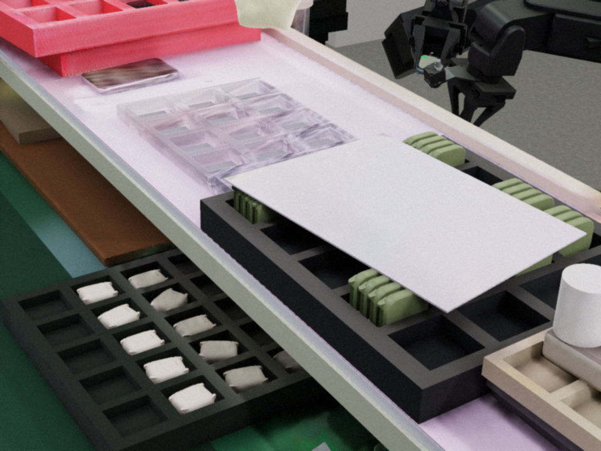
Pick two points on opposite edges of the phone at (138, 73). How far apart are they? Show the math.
Actual span ≈ 13.1 cm
Edge pixels: (87, 85), (172, 66)
Span in pixels = √((172 − 87)² + (85 − 66)²) = 87 px
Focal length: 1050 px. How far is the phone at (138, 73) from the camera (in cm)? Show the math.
Distance from the camera = focal length × actual span / span in pixels = 1050 × 13.1 / 87 = 158.1 cm
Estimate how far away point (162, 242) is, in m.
1.552
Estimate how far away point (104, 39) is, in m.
1.497
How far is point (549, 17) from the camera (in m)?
1.548
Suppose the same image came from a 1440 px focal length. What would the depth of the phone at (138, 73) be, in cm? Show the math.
Distance from the camera = focal length × actual span / span in pixels = 1440 × 13.1 / 87 = 216.8 cm
